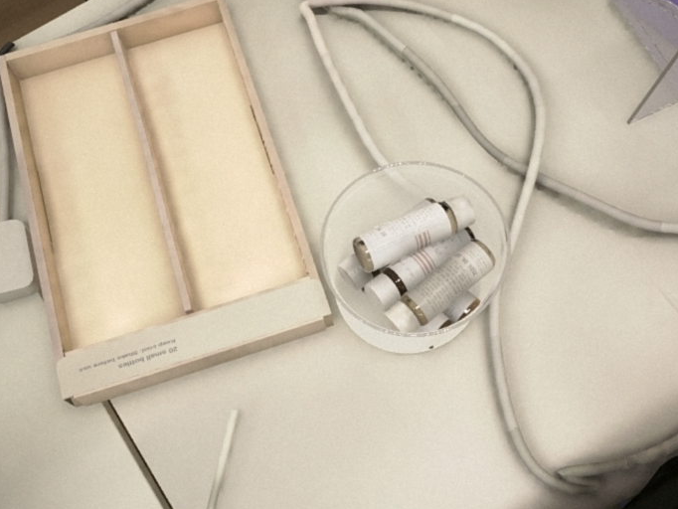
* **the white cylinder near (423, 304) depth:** 49.7 centimetres
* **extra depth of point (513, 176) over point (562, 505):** 8.9 centimetres
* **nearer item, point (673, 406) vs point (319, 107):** point (673, 406)
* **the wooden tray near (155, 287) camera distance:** 56.5 centimetres
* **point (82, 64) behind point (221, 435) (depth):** 11.6 centimetres
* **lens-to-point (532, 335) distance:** 54.4 centimetres
